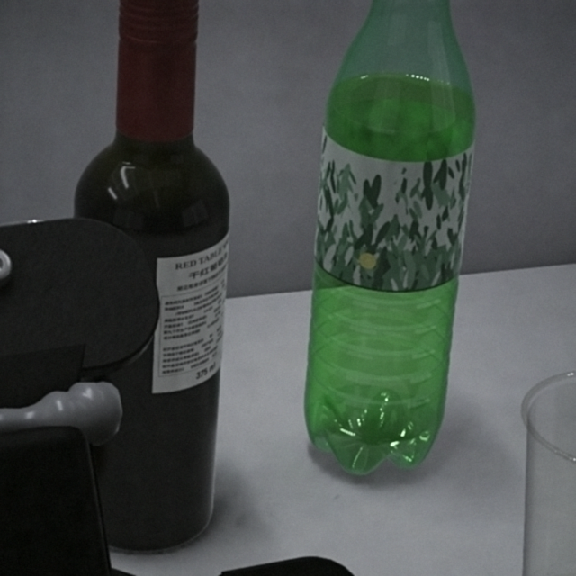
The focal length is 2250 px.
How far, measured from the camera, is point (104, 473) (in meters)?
0.896

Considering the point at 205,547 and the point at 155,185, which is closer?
the point at 155,185

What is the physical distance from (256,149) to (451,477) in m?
0.197

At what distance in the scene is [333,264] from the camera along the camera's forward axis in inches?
36.37

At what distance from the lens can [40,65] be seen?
1.018 meters

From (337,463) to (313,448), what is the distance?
0.051ft

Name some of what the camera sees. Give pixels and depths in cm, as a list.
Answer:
- green soda bottle [409, 265]: 91.3 cm

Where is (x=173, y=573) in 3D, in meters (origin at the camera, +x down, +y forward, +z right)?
(0.114, 0.902, -0.046)

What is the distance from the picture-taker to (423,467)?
98.2cm

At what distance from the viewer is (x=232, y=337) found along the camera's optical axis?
1.072 meters

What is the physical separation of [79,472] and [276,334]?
763mm

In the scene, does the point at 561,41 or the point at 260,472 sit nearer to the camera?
the point at 260,472

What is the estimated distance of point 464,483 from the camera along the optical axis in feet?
3.191

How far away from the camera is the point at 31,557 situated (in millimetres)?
311

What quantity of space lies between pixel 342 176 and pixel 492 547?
0.167 m

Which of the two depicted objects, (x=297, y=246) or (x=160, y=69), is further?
(x=297, y=246)

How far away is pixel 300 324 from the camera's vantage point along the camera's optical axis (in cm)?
108.8

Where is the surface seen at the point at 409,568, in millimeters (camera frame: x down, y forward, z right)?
(114, 915, 49)
